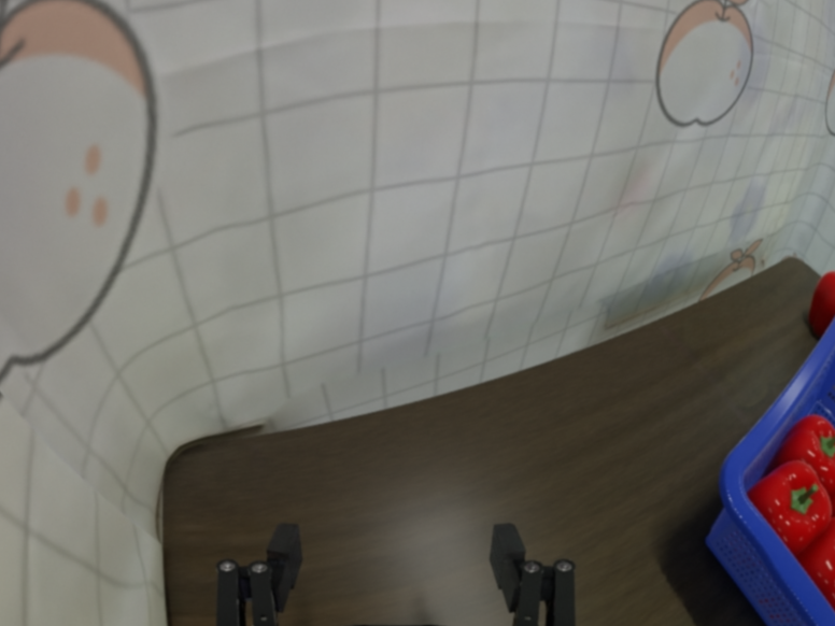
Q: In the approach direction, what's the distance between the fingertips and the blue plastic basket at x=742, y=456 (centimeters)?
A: 7.0 cm ahead.
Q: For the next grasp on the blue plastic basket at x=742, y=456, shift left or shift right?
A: Right, as far as I can tell.
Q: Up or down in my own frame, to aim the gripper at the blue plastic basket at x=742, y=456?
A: Shift down.
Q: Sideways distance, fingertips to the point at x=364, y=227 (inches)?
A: Estimate: 0.9 in to the left.
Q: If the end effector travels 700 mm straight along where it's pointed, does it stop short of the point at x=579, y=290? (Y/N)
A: N.
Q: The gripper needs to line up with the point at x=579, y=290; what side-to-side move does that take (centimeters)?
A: Just about 21.5 cm to the right.
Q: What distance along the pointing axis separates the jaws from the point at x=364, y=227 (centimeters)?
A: The point at x=364, y=227 is 17.4 cm ahead.
